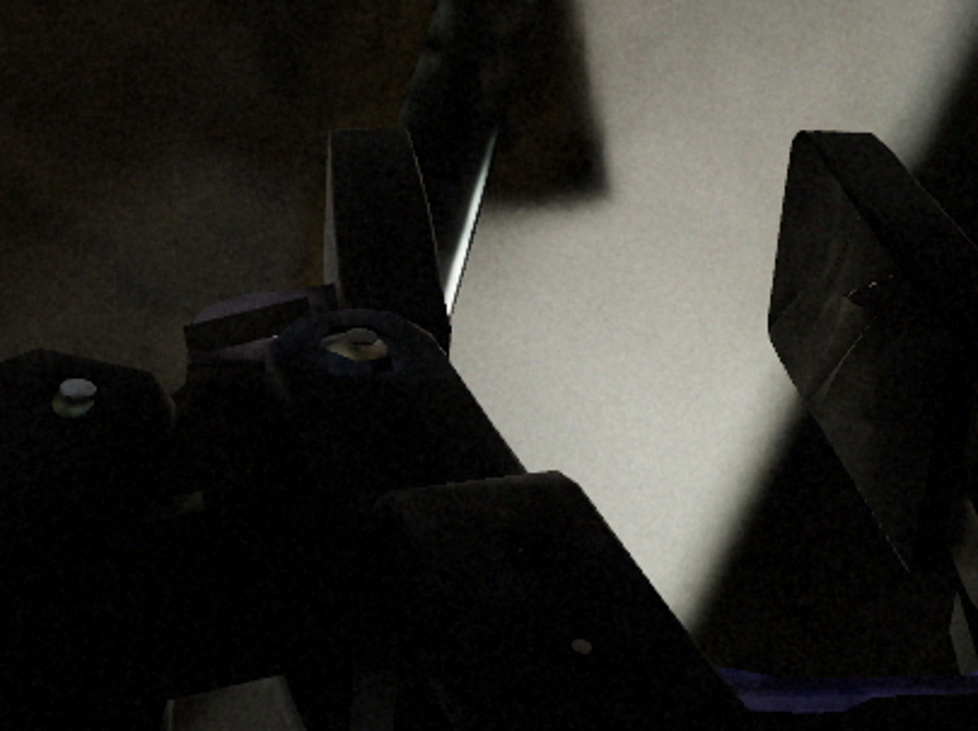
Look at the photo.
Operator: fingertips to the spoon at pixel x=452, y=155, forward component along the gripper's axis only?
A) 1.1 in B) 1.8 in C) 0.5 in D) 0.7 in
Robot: A
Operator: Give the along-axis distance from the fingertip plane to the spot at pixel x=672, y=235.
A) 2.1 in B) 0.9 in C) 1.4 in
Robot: C
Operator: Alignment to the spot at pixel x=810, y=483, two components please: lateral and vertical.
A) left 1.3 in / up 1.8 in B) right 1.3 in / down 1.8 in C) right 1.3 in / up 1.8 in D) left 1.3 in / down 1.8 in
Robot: B
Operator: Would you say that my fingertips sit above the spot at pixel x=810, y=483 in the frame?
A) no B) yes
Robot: B
